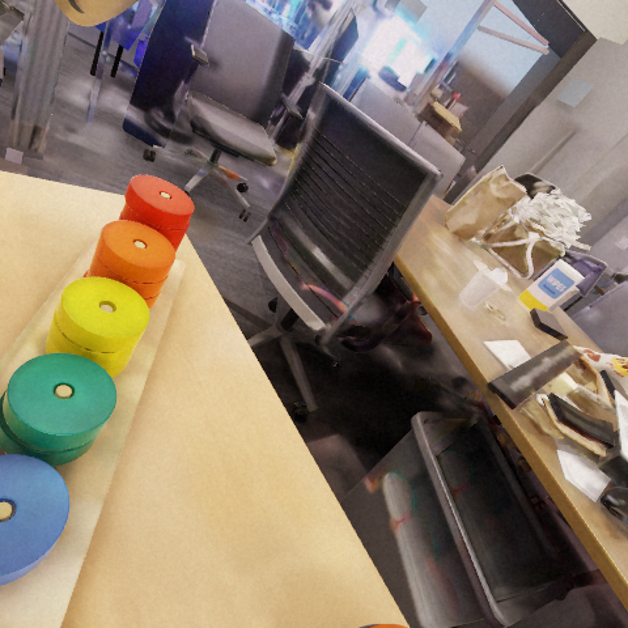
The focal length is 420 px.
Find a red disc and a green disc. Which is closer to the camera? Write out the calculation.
Red disc: at (172, 211), depth ≈ 22.7 cm
Green disc: at (7, 438), depth ≈ 14.6 cm
Comparison: 14.6 < 22.7
Answer: green disc
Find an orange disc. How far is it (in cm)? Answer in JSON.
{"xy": [100, 271], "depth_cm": 20.3}
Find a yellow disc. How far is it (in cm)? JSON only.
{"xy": [75, 318], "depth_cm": 16.9}
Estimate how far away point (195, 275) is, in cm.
30.9
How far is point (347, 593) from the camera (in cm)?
19.2
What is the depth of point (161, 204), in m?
0.227
